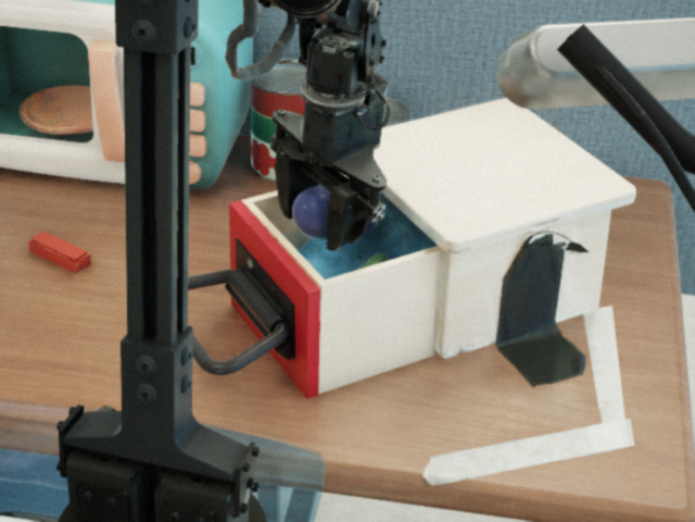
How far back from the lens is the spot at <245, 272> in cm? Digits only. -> 87.5
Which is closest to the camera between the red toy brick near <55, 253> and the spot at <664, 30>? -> spot at <664, 30>
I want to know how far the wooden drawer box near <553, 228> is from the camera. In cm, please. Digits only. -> 87.1
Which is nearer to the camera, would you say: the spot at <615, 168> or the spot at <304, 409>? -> spot at <304, 409>
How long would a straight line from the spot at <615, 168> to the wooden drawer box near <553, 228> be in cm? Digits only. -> 25.7
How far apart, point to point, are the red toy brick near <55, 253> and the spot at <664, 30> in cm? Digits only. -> 59.9
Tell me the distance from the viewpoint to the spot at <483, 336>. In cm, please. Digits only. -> 89.3
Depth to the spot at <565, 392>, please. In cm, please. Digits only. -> 86.3
